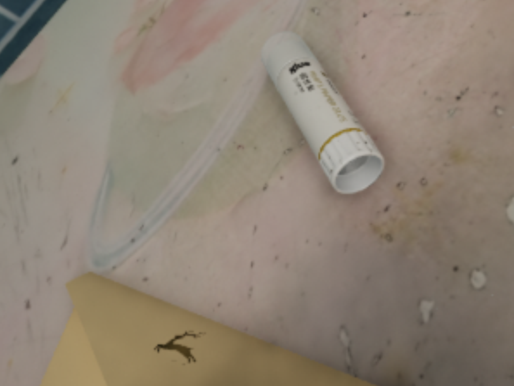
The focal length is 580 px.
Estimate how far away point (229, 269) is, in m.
0.286
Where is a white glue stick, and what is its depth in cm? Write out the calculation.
Location: (321, 118)
Opposite edges: (306, 138), (351, 111)
Size in pixels = sqrt((351 - 306)^2 + (138 - 111)^2) = 52 px
True size ≈ 2.4 cm
Depth = focal length * true size / size in pixels = 580 * 2.4 / 52 = 26.8 cm
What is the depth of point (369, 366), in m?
0.226
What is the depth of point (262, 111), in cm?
32.3
